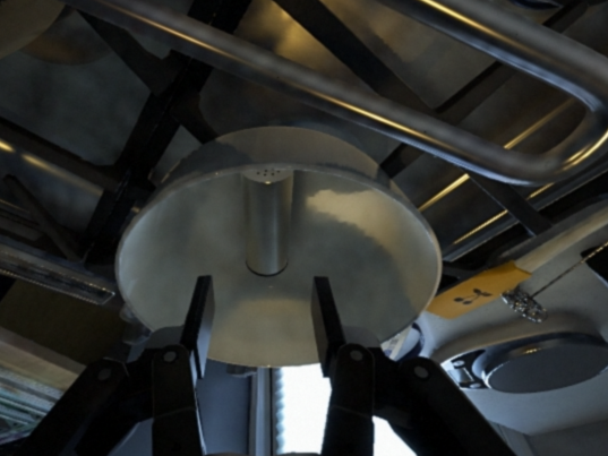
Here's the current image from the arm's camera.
Between the metal cylinder @ (266, 187) and the silver kitchen scale @ (562, 363), the one more in the foreground is the metal cylinder.
Between the point at (224, 155) and the point at (248, 444), the one more in the foreground is the point at (224, 155).
When the point at (274, 77) and the point at (487, 284) are compared by distance to the camera, the closer is the point at (274, 77).
The point at (144, 280) has a depth from the camera of 0.192m.
Seen from the camera, the point at (340, 333) lies at a depth of 0.117m.
In camera coordinates, the point at (214, 5) has a depth of 0.164m.
The distance of the metal cylinder @ (266, 187) from the point at (487, 284) is about 0.286m.
